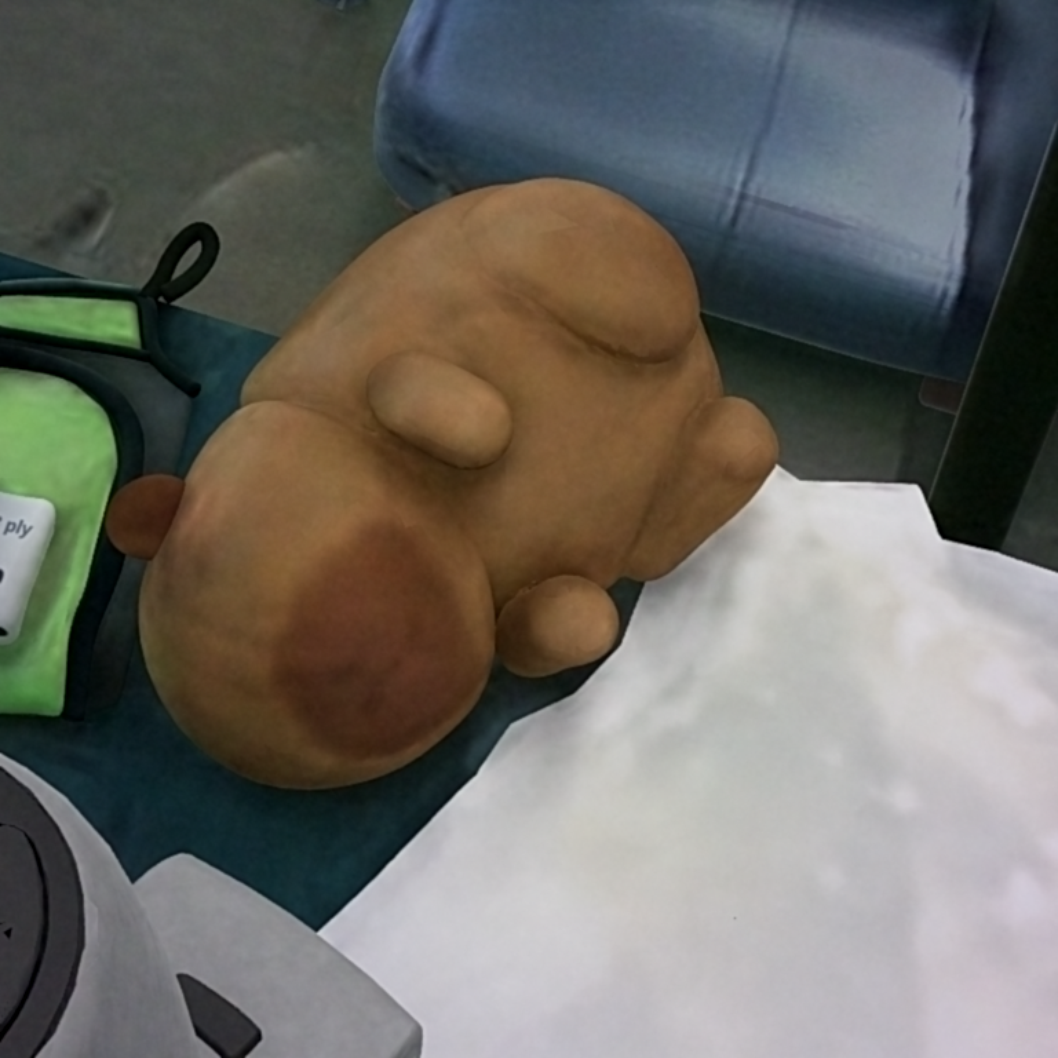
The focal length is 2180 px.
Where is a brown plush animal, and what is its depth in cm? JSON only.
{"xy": [594, 458], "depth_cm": 65.2}
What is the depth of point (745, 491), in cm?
68.9
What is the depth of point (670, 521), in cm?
68.8
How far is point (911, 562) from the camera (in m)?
0.73
